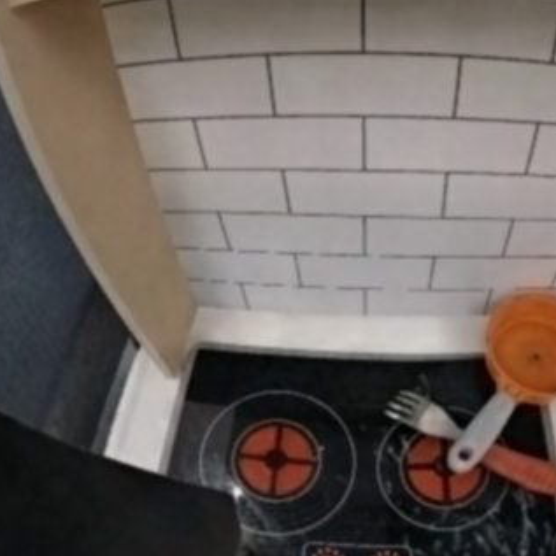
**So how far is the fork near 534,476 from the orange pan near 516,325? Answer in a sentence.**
The fork near 534,476 and the orange pan near 516,325 sit about 13.1cm from each other.

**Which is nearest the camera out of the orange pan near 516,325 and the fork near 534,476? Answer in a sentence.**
For the orange pan near 516,325 versus the fork near 534,476, closer to the camera is the fork.

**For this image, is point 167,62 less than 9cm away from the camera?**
No.

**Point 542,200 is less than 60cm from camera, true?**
Yes.

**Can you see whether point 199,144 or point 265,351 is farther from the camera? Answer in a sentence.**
Of point 199,144 and point 265,351, the more distant from the viewpoint is point 265,351.

